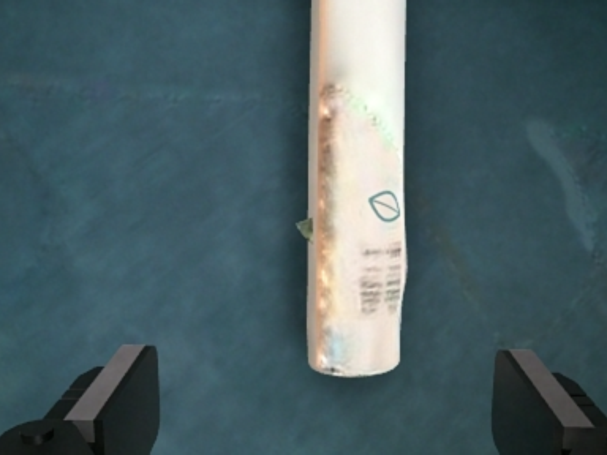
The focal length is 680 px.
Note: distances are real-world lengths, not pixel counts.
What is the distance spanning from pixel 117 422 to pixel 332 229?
149 millimetres

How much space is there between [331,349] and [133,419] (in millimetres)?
139

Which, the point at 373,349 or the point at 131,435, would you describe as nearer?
the point at 131,435

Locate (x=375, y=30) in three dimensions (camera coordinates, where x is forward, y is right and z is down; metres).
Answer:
(0.253, 0.027, -0.073)

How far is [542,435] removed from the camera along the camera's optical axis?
117 millimetres

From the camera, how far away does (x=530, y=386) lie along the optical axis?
127 mm

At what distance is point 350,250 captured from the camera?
10.15 inches

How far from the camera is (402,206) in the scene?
0.268m

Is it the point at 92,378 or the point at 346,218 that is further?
the point at 346,218

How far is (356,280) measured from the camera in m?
0.258

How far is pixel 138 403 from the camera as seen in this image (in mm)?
135

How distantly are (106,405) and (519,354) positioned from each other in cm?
8.3

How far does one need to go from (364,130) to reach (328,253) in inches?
1.92

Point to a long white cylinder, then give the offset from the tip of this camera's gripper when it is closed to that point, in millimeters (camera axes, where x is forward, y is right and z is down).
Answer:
(373, 239), offset (105, 22, -31)

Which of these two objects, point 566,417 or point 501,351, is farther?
point 501,351

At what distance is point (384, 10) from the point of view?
25.4cm

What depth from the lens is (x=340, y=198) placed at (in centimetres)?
25.7

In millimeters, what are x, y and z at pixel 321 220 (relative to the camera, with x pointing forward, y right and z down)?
(263, 7, -3)
